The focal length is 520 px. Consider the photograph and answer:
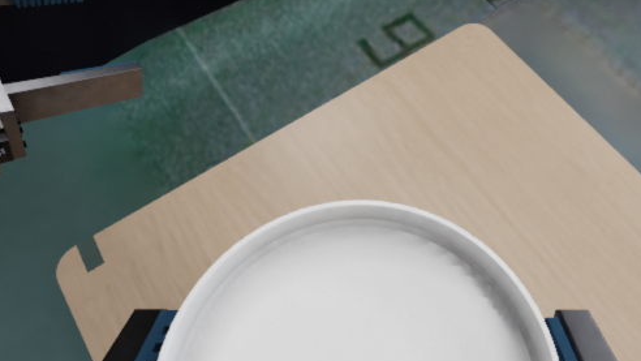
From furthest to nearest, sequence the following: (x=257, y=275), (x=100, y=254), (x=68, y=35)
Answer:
(x=68, y=35)
(x=100, y=254)
(x=257, y=275)

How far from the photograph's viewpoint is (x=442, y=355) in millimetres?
77

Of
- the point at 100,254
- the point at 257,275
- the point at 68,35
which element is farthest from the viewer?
the point at 68,35

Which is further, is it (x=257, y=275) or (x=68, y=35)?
(x=68, y=35)

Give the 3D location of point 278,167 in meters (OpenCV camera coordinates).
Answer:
(-0.047, -0.015, 0.615)

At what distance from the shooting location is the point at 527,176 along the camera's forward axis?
580mm

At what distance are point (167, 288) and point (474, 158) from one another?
1.205 feet

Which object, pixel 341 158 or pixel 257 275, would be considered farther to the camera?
pixel 341 158

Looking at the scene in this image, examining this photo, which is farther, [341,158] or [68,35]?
[68,35]

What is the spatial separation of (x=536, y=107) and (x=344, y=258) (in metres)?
0.604

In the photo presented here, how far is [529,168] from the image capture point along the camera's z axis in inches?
22.99

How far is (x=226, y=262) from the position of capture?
80 millimetres

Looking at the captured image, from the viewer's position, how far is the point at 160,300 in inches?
21.87

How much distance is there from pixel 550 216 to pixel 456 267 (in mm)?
527

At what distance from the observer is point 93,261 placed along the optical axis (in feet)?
1.912

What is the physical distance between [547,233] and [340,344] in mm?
528

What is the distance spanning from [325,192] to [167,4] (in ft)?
3.550

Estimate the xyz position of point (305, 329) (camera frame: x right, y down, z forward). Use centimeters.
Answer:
(-0.2, 2.3, 8.1)

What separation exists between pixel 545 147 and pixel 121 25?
47.80 inches

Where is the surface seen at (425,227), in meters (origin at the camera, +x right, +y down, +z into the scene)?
(0.017, 0.008, 0.084)

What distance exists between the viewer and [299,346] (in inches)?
3.14

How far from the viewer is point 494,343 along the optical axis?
0.077m

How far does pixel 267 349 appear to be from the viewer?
0.080 metres
